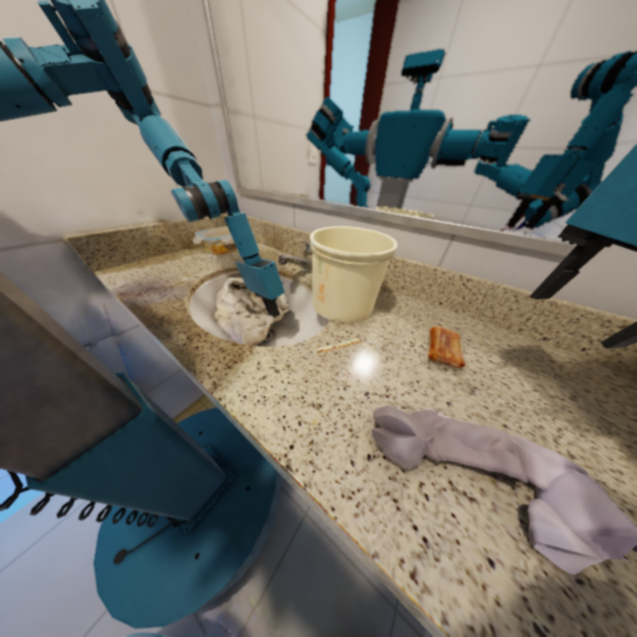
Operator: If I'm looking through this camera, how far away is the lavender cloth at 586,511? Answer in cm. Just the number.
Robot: 19.6
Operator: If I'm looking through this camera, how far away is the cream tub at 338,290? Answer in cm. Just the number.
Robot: 41.6
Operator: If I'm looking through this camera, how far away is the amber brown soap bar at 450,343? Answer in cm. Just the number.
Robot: 40.0
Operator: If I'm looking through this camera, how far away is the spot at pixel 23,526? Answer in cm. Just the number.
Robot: 77.5
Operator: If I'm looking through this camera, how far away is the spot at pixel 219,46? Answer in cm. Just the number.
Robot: 56.8
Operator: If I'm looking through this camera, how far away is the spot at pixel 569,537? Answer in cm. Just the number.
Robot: 17.7
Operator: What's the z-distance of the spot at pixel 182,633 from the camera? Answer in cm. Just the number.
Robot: 61.9
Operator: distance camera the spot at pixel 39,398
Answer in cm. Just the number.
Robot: 23.2
